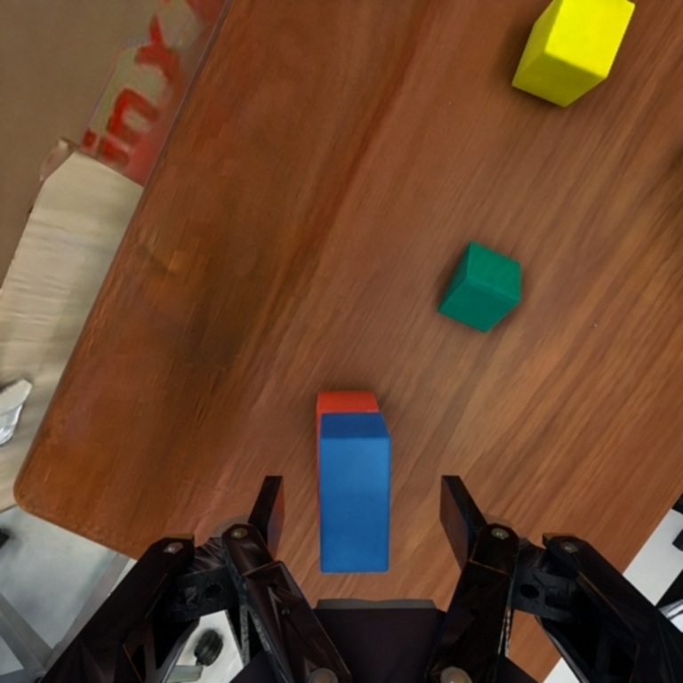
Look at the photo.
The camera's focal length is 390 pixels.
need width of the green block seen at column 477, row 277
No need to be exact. 3 cm
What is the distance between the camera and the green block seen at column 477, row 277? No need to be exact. 18 cm
